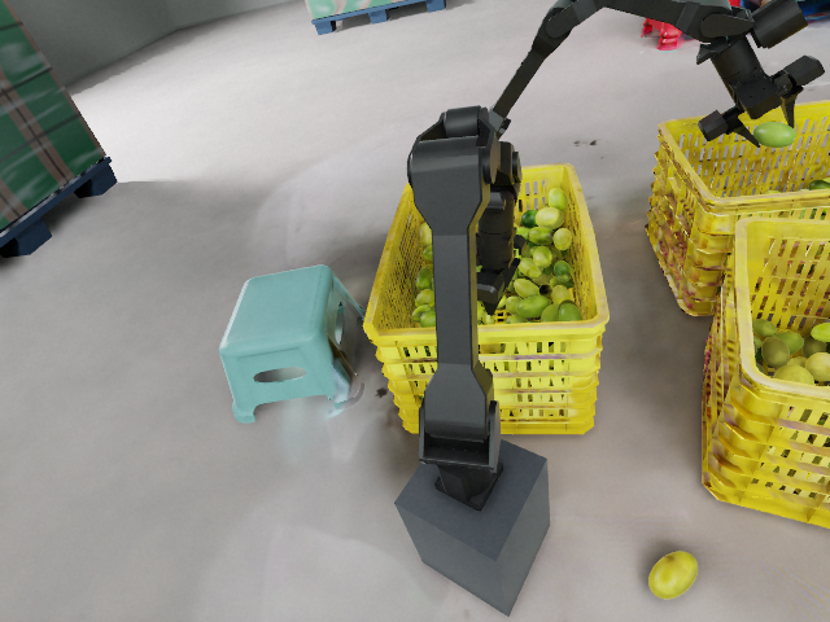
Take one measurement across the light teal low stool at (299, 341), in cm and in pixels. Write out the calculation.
Real span ≈ 28.1 cm
Edges: (219, 353), (355, 333)
Span in the image = √((355 − 219)² + (353 − 333)²) = 137 px
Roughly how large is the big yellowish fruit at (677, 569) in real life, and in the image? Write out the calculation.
Real span ≈ 7.1 cm
Edges: (653, 594), (692, 556)
Span in the image = √((692 − 653)² + (594 − 556)²) = 54 px
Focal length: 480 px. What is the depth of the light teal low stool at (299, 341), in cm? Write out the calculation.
Distance = focal length × real span ÷ span in the image = 480 × 28.1 ÷ 137 = 98.5 cm
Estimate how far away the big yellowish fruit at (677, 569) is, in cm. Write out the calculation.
Distance = focal length × real span ÷ span in the image = 480 × 7.1 ÷ 54 = 63.1 cm
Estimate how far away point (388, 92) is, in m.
2.462
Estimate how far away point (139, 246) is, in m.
1.712
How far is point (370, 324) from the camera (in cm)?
72.6
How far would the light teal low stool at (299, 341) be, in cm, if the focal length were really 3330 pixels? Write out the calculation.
Distance = focal length × real span ÷ span in the image = 3330 × 28.1 ÷ 137 = 683.0 cm
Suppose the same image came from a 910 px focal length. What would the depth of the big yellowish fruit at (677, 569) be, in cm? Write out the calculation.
Distance = focal length × real span ÷ span in the image = 910 × 7.1 ÷ 54 = 119.6 cm
